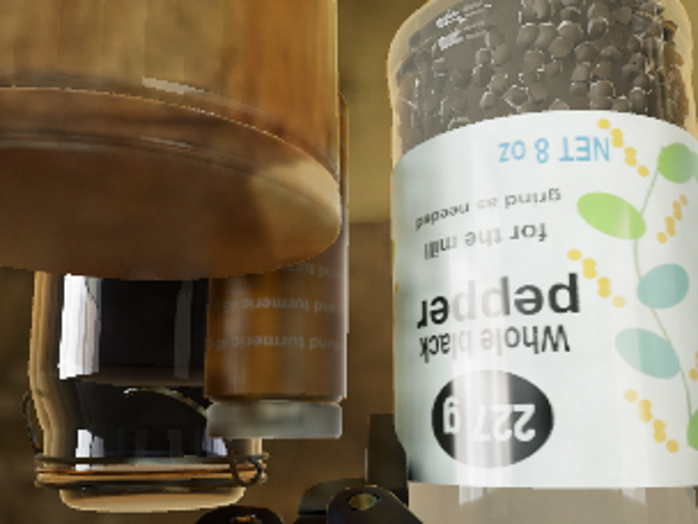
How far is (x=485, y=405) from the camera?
0.122 metres

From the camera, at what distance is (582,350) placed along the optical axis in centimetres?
11.8

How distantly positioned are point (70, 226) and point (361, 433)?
0.758ft

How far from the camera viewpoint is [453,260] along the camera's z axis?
0.132 meters

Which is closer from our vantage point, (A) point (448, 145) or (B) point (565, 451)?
(B) point (565, 451)

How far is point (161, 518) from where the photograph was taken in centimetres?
35.8

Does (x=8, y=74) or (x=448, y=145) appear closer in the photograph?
(x=8, y=74)

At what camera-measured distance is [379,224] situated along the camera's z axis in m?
0.377

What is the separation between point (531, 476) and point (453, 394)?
0.020m

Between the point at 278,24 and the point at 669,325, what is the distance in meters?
0.087

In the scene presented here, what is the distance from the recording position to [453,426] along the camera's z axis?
12.5 centimetres

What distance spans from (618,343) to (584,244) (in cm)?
1.8

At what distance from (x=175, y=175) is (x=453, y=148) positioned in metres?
0.051

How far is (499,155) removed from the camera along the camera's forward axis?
130 millimetres

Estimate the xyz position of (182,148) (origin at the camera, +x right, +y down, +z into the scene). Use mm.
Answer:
(-26, -18, 114)

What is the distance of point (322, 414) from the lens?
204 millimetres

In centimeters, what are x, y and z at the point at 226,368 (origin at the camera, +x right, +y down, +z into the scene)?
(-3.4, 3.0, 20.3)

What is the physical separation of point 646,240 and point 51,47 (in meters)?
0.102

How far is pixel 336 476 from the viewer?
1.147 feet

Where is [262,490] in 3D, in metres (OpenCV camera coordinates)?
(-0.042, 0.113, 0.354)

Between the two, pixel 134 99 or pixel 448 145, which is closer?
pixel 134 99
